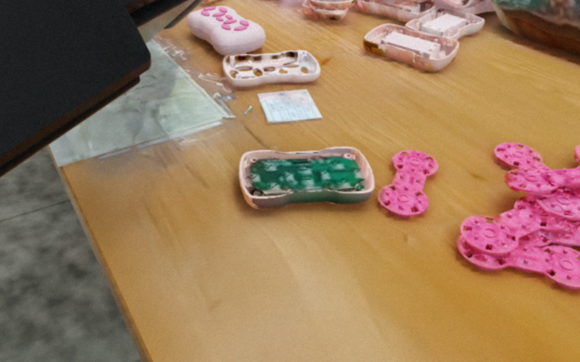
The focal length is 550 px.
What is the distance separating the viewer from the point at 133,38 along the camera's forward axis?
20.6 centimetres

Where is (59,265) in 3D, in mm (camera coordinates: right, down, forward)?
(-567, 208, 1323)

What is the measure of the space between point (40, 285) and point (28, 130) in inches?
49.20

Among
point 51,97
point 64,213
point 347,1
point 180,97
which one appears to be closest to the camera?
point 51,97

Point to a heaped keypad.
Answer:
(529, 258)

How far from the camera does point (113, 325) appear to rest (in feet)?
3.901

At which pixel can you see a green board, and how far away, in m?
(341, 175), 0.364 m

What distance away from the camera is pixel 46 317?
1198mm

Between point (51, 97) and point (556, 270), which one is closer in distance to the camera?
point (51, 97)

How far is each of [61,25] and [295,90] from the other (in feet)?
1.053

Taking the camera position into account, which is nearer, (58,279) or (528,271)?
(528,271)

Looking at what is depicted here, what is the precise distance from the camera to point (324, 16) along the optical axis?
62.6cm

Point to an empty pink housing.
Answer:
(412, 41)

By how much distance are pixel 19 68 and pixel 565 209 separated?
309mm

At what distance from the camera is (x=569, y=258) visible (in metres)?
0.325

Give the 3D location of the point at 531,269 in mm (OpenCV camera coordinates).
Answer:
(136, 50, 316)

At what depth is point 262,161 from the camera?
1.228ft

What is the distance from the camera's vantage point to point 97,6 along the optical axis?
0.195 metres

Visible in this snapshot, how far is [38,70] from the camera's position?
16.8 cm

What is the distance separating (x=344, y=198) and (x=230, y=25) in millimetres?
274
